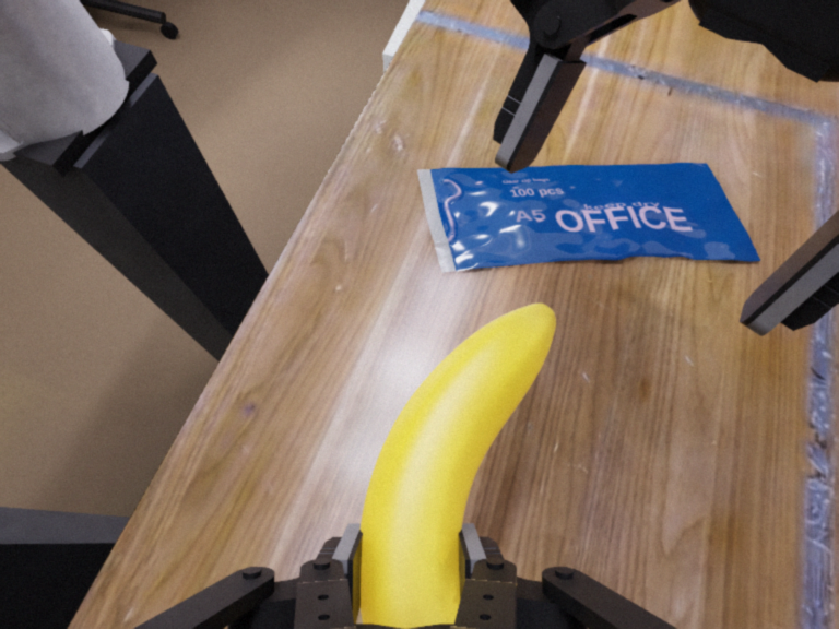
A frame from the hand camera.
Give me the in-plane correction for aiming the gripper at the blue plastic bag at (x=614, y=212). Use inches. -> 7.3 right, then 8.2 up
